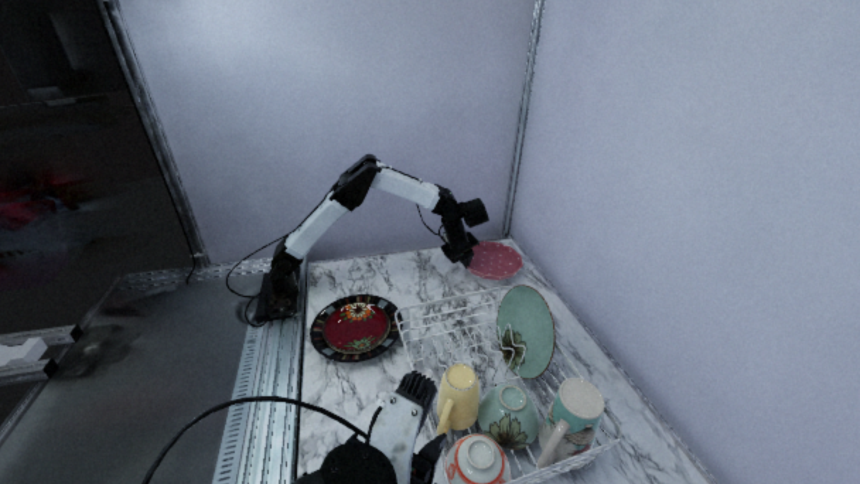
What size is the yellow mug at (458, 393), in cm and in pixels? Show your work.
True size ≈ 12.4 cm
Opposite edges: (458, 362), (458, 430)
Apparent size = 430 − 362 = 68 px
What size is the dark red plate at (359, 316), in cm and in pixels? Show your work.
True size ≈ 16.4 cm
Opposite edges: (322, 326), (388, 326)
Apparent size = 388 − 322 = 66 px
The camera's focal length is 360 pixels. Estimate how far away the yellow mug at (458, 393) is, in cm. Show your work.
Distance from the camera = focal length × true size / apparent size = 360 × 12.4 / 68 = 65.6 cm
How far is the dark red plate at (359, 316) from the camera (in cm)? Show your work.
Distance from the camera = focal length × true size / apparent size = 360 × 16.4 / 66 = 89.5 cm
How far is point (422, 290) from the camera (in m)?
1.06
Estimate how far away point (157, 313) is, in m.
0.95
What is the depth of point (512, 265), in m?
1.16
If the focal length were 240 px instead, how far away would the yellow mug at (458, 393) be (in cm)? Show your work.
Distance from the camera = focal length × true size / apparent size = 240 × 12.4 / 68 = 43.8 cm
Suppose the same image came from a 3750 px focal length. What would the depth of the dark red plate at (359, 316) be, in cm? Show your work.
Distance from the camera = focal length × true size / apparent size = 3750 × 16.4 / 66 = 931.8 cm
